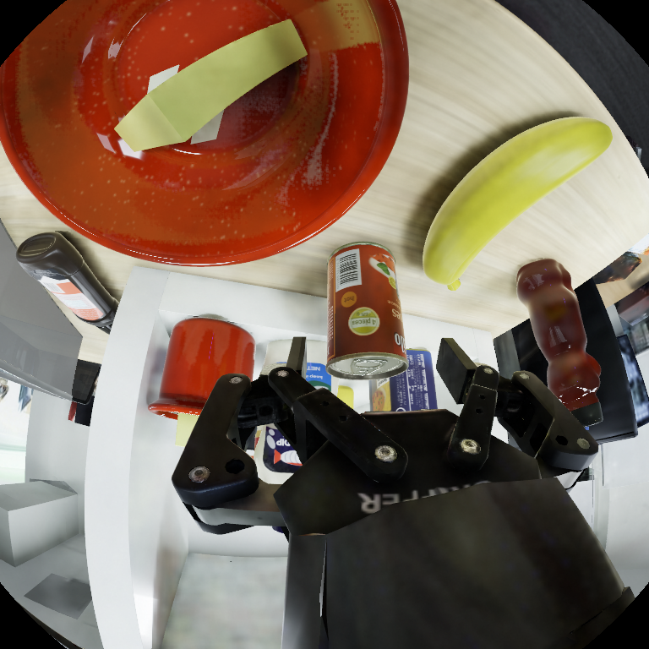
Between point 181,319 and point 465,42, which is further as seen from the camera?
point 181,319

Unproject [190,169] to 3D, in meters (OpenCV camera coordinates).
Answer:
(-0.072, -0.083, 0.126)

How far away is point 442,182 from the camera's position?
0.14 meters

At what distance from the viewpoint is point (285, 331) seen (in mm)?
239

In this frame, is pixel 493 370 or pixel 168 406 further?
pixel 168 406

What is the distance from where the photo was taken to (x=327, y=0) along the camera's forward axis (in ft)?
0.15

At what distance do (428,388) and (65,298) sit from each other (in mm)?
371

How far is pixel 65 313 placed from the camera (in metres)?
0.29

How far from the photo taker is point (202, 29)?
64mm

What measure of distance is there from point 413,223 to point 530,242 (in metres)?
0.10

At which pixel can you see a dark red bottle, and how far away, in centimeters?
[564, 315], 16.7 centimeters

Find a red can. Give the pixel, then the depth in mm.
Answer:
(358, 296), 175 mm

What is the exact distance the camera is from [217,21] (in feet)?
0.20

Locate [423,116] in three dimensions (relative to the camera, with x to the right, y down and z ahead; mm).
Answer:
(48, -101, 107)

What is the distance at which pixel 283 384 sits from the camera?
0.349 ft

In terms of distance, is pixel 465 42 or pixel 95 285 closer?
pixel 465 42

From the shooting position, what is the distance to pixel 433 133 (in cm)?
11.5

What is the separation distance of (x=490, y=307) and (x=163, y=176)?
1.025 ft

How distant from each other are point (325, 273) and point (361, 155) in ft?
0.48

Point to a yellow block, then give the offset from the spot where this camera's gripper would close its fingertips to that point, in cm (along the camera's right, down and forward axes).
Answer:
[197, 87], offset (-6.3, -7.7, -11.7)
